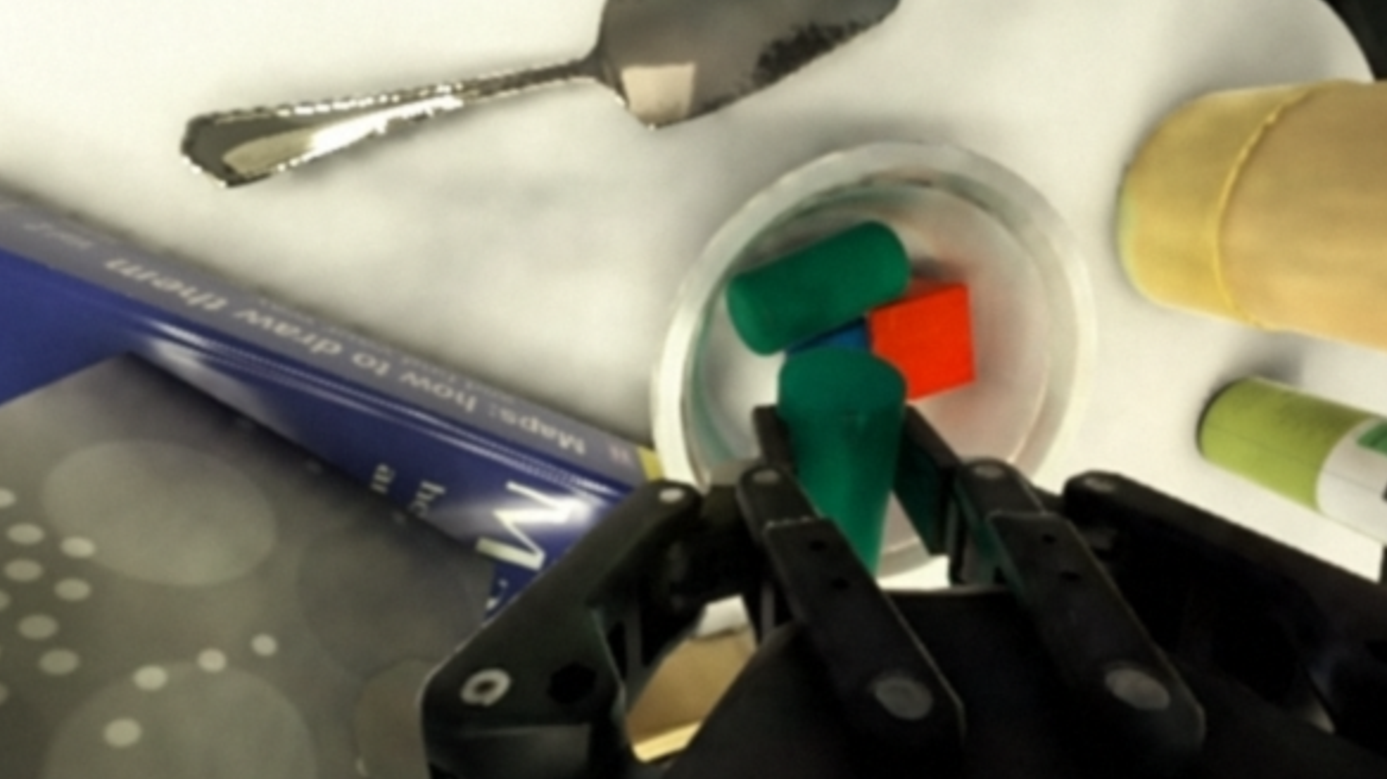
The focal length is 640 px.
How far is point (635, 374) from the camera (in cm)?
24.7
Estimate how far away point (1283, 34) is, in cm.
27.7
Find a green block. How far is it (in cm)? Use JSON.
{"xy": [839, 274], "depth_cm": 21.6}
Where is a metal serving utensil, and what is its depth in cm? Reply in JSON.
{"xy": [704, 51], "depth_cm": 21.9}
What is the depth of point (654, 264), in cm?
23.7
